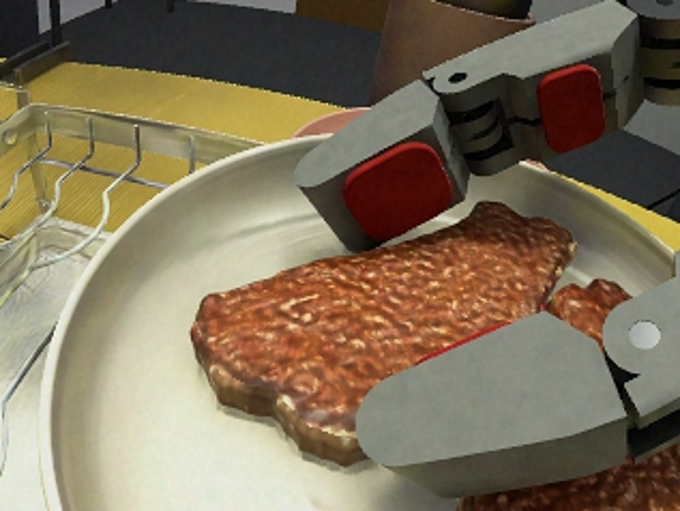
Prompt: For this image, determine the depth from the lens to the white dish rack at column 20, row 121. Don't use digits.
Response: Twenty-seven centimetres

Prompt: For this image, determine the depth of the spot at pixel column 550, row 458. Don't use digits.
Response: Nine centimetres

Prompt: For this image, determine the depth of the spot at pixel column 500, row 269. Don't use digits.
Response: Seventeen centimetres

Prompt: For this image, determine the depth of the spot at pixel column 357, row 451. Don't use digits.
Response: Twelve centimetres

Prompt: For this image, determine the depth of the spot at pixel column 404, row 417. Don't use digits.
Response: Ten centimetres

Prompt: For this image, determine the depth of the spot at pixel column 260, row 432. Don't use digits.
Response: Thirteen centimetres

